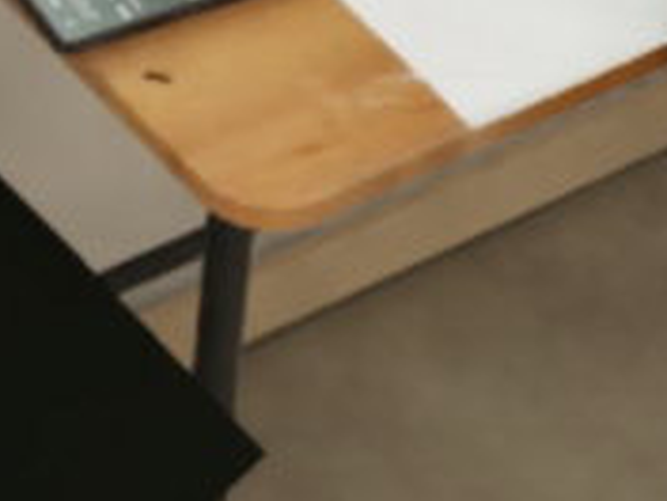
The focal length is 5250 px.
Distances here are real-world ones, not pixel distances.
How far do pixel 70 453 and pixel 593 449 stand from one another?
3.375 ft

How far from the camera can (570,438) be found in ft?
11.991

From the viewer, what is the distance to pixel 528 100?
2817 millimetres

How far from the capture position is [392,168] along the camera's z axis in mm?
2772

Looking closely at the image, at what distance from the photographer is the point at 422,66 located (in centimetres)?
283.0

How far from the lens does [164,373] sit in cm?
273.1

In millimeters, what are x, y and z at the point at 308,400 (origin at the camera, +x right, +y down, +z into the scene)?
(-17, 104, 3661)

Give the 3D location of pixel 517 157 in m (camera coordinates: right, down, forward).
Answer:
(0.132, -0.067, 3.762)

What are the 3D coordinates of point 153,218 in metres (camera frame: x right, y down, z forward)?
(-0.122, -0.022, 3.558)

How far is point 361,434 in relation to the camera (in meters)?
3.641

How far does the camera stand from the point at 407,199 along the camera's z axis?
372.1 cm

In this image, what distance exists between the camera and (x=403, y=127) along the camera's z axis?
2.795 metres

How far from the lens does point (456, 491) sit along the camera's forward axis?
142.12 inches
